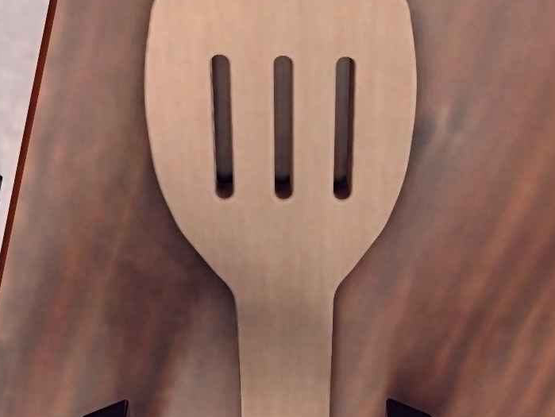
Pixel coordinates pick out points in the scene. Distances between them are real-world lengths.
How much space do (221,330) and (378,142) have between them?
0.050 meters

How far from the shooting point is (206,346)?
0.166 metres

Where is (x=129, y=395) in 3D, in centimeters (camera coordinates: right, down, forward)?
(-3.0, 3.8, 17.1)

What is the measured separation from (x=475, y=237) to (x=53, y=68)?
0.263 feet

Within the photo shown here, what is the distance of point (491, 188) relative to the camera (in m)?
0.151

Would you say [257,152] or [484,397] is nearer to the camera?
[257,152]

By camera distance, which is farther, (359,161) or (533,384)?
(533,384)

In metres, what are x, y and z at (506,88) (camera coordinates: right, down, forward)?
(0.039, -0.020, 0.143)

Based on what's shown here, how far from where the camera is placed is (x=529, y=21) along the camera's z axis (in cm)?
13.9

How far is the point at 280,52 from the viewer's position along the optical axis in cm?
13.2

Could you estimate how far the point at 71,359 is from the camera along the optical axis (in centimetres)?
16.7

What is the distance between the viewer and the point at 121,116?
147 millimetres

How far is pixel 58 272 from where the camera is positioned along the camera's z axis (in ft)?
0.524

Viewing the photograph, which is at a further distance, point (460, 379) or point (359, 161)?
point (460, 379)

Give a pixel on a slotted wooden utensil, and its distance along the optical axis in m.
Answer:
[258,245], 0.146 m

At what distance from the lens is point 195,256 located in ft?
0.517

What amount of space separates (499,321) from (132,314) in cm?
7.0

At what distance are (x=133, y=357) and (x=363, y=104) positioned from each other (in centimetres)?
6.9
